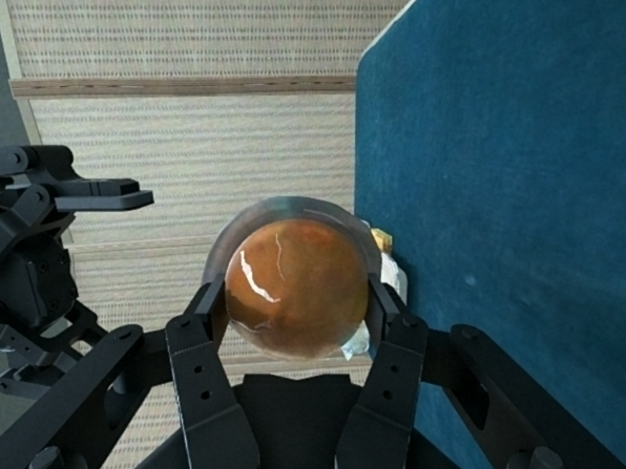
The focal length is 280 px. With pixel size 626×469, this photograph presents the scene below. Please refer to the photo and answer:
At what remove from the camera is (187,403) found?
68 millimetres

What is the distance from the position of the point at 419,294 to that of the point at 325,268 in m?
0.365

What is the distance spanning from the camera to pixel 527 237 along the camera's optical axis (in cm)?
24.6

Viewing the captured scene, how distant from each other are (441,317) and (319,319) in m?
0.321

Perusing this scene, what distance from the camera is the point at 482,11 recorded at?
26.6cm

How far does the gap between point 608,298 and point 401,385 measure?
20.1 cm

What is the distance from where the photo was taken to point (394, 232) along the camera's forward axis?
0.516 metres

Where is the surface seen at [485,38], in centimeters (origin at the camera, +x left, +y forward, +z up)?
(-16.5, 26.6, 19.0)

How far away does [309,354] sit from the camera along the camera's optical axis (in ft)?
0.422

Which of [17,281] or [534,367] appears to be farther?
[534,367]

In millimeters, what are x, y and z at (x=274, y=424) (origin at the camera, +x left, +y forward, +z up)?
(10, 71, -45)

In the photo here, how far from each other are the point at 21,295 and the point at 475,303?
37.3 centimetres

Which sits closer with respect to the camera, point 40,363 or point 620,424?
point 40,363

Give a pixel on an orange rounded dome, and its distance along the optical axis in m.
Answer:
[301,310], 0.118 m

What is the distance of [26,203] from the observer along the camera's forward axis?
12.5 centimetres

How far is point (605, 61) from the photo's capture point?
0.177 m

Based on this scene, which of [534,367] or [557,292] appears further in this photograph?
[534,367]

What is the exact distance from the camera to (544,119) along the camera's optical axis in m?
0.219
